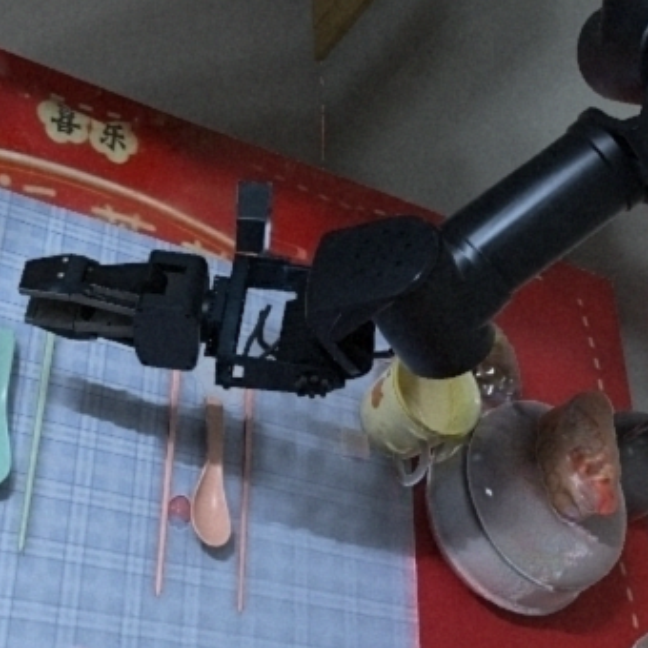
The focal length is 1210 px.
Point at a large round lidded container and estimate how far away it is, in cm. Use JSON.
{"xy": [572, 553], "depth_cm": 113.8}
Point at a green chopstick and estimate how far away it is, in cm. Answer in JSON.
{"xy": [35, 443], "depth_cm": 98.6}
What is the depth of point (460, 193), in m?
1.974
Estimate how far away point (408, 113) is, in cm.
220.2
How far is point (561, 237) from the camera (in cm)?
88.6
